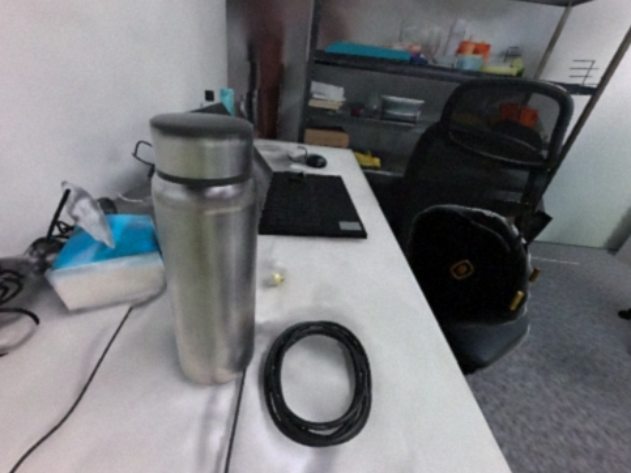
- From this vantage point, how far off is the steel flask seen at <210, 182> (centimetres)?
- 17.5 cm
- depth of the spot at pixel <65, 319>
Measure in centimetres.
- 31.5 cm
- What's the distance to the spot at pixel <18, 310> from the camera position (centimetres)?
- 30.7 cm
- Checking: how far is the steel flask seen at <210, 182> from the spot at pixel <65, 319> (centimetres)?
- 30.6 cm
